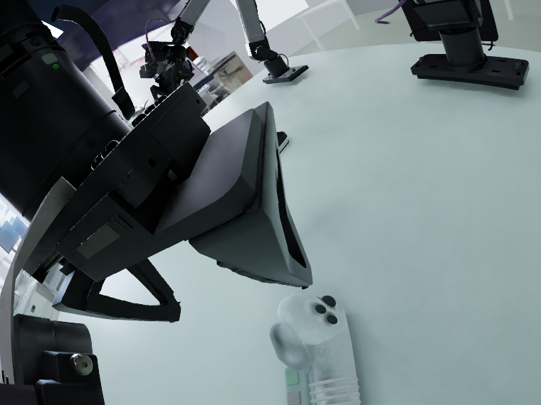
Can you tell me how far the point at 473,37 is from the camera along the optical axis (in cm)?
22.7

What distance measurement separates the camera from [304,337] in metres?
0.168

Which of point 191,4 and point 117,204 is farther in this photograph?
point 191,4

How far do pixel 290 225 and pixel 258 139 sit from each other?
5.1cm

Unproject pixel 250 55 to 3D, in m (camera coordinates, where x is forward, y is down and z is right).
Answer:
(0.732, -0.462, -0.061)

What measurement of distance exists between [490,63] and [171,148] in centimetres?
43.4

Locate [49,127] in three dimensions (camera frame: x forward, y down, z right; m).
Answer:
(0.056, -0.023, -0.066)

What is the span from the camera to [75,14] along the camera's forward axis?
0.073m

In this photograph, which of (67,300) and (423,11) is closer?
(67,300)

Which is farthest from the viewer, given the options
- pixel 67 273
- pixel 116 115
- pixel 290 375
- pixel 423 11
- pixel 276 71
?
pixel 276 71

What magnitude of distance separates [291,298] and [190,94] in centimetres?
16.1

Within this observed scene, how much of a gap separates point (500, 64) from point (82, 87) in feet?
1.491

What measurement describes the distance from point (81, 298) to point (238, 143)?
0.118m

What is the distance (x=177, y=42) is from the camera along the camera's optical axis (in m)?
0.634

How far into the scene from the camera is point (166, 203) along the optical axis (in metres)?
0.065

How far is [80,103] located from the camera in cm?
6.5

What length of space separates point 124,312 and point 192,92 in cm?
12.0

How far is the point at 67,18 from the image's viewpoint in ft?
0.232

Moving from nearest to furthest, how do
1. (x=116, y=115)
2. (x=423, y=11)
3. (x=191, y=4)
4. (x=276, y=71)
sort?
(x=116, y=115) < (x=423, y=11) < (x=191, y=4) < (x=276, y=71)

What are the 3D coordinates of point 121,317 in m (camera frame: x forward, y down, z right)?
(0.118, 0.063, -0.082)

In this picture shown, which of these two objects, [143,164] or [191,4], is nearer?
[143,164]

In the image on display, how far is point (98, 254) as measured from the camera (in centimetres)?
6.3

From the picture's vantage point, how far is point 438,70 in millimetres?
307
